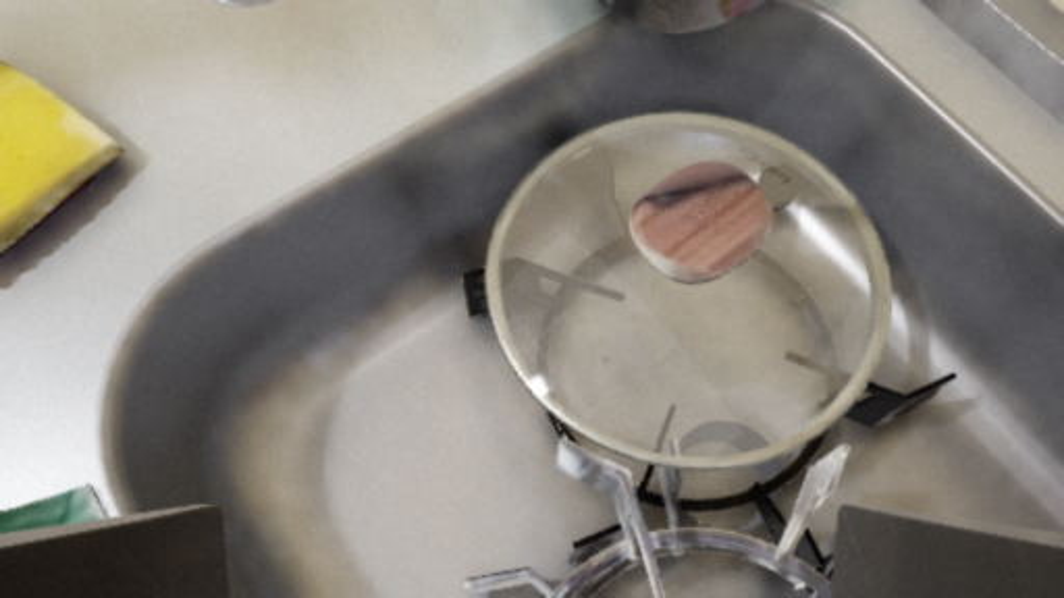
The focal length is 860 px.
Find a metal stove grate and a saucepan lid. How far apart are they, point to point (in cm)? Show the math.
Metal stove grate: pixel (512, 578), depth ≈ 34.3 cm
Saucepan lid: pixel (684, 341), depth ≈ 36.5 cm
Difference across the image ≈ 11.9 cm
Depth difference = 36.5 − 34.3 = 2.2 cm
Distance = √(difference across the image² + depth difference²) = √(11.9² + 2.2²) = 12.1 cm
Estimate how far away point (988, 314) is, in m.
0.413
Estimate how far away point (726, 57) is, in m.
0.443
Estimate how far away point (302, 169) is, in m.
0.365
